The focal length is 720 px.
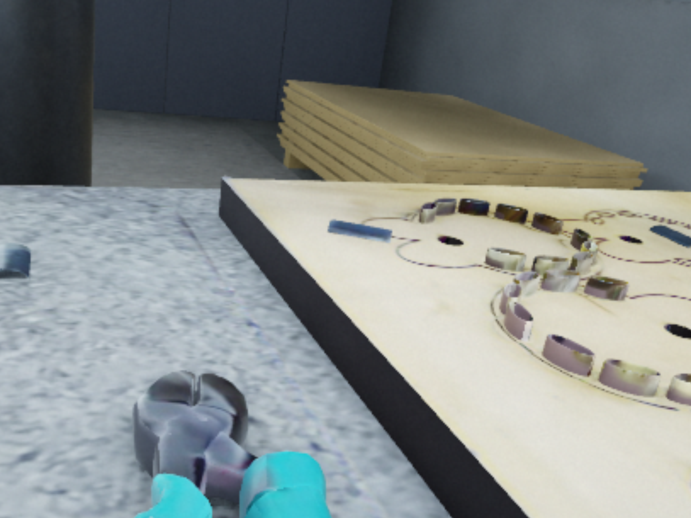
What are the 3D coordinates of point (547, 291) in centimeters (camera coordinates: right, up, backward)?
(6.9, -1.1, -24.3)

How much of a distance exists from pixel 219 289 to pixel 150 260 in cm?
3.4

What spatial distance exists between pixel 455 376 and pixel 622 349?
0.061 meters

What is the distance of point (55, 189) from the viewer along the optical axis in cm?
32.8

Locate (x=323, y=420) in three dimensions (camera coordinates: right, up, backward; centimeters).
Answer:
(-0.6, -4.1, -18.4)

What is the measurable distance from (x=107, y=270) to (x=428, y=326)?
11.8cm

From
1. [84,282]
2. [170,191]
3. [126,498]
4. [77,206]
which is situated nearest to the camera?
[126,498]

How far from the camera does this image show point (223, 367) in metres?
0.202

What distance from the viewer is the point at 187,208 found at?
330 millimetres

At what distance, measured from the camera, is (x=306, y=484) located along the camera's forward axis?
13.5 centimetres

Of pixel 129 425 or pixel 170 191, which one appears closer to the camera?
pixel 129 425

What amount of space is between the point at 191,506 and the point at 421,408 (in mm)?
62

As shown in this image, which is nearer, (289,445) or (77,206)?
(289,445)

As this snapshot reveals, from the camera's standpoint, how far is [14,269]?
234 millimetres

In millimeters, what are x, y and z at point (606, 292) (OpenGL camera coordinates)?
(89, -12, -244)

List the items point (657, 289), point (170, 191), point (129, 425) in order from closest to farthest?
point (129, 425), point (657, 289), point (170, 191)

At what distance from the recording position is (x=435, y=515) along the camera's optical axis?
0.513ft

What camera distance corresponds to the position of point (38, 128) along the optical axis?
0.516 metres

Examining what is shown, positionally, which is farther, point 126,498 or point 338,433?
point 338,433

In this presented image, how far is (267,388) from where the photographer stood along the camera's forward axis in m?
0.195

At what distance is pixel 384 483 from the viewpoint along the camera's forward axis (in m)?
0.164

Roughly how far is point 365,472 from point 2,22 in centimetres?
44.1

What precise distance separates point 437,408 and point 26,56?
444 mm
